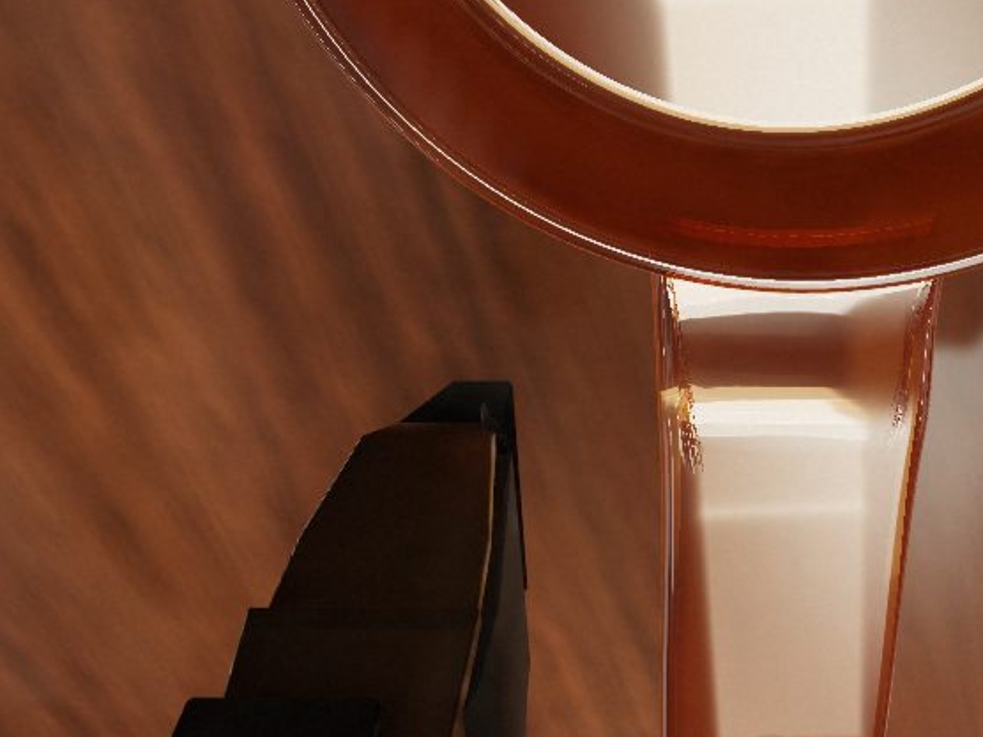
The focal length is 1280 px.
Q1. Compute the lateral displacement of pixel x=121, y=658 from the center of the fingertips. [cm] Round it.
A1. From here, 8 centimetres left.

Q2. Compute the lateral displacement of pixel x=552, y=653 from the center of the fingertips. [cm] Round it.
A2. From here, 2 centimetres left.

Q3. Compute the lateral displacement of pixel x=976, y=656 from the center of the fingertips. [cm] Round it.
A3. From here, 3 centimetres right.

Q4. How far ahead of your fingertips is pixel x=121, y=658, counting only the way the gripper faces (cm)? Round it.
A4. Estimated 2 centimetres.

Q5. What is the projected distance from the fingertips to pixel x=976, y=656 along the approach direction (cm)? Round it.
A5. 2 centimetres ahead.

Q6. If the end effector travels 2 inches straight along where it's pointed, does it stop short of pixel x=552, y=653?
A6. No

